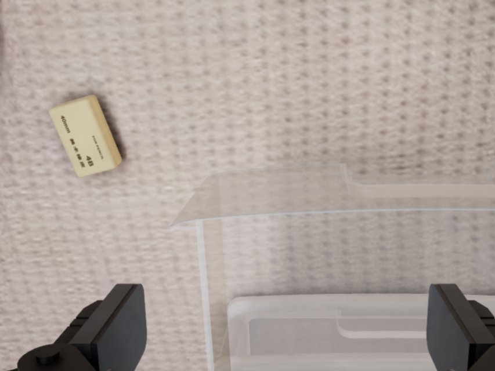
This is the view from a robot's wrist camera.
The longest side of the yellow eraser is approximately 4.3 cm.
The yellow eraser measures 2.7 cm across.
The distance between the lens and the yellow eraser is 30.6 cm.
